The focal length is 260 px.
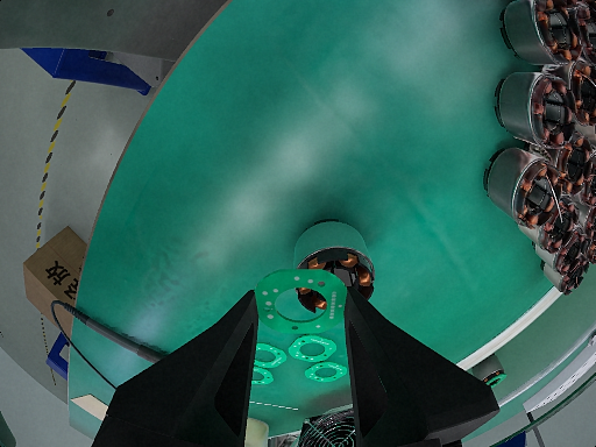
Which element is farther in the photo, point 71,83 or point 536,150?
point 71,83

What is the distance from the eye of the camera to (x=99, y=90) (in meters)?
0.746

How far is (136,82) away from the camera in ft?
2.168

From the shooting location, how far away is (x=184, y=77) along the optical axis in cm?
11.6

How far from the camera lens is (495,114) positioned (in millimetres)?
118

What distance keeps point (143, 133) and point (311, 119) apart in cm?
10.1

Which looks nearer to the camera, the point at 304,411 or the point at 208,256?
the point at 208,256

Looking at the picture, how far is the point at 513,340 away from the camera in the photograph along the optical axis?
0.841 feet

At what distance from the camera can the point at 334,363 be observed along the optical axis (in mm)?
225

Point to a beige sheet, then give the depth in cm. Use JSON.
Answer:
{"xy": [89, 396], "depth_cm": 39.8}

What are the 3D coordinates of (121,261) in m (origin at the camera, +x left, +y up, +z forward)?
(0.146, -0.031, 0.176)

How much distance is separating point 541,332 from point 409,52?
0.462m

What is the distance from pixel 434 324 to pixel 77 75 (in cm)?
85.6

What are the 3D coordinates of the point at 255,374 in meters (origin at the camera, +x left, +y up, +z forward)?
(0.046, -0.164, 0.243)

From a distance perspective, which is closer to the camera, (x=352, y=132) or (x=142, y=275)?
(x=352, y=132)

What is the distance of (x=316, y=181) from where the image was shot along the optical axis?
144mm

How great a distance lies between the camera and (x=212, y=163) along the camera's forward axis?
0.140 m

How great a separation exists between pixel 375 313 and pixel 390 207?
8.8 cm

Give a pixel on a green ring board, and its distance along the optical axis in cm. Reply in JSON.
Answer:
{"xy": [319, 339], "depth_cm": 20.6}
